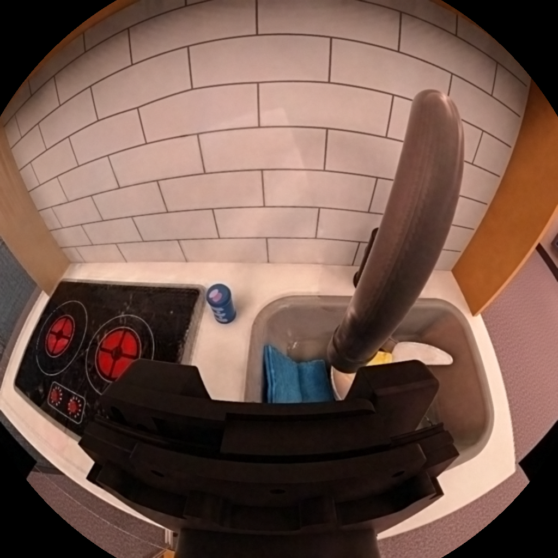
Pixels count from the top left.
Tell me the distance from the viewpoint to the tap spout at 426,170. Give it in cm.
approx. 4.4 cm
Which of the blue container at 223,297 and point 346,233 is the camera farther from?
point 346,233
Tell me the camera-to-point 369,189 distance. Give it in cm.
approx. 17.5 cm
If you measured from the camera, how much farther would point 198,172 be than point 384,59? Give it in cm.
approx. 8.1 cm
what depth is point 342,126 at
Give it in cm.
approx. 13.5 cm
